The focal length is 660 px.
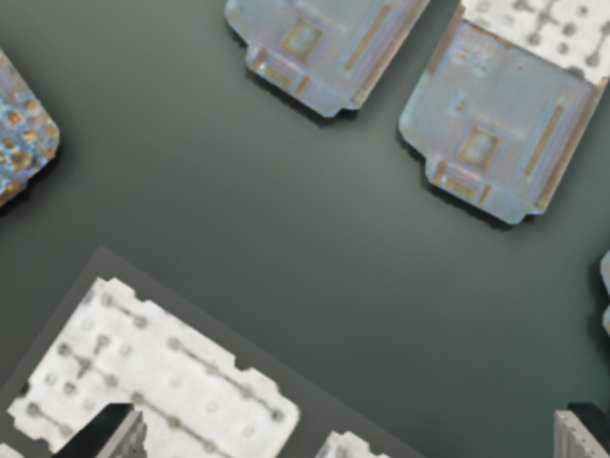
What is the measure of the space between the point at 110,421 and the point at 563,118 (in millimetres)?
143

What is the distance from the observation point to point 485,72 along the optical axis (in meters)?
0.186

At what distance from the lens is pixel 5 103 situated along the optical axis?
187 millimetres

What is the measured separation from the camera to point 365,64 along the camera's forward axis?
18.5 centimetres

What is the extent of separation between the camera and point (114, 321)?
0.624 ft

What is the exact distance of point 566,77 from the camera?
0.608 ft

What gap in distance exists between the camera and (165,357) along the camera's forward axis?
190 mm

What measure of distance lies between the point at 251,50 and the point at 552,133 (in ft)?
0.298

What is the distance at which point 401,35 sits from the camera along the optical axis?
0.185m

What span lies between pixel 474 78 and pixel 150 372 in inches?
4.91

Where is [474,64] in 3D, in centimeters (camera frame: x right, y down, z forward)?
(5.0, -4.8, 18.6)

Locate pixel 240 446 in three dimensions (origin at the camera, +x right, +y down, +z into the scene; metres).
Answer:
(-0.018, 0.060, 0.191)

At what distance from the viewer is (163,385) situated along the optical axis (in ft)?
0.625

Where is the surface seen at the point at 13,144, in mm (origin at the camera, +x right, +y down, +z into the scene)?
(-82, -24, 187)

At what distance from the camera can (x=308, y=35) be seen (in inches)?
7.32
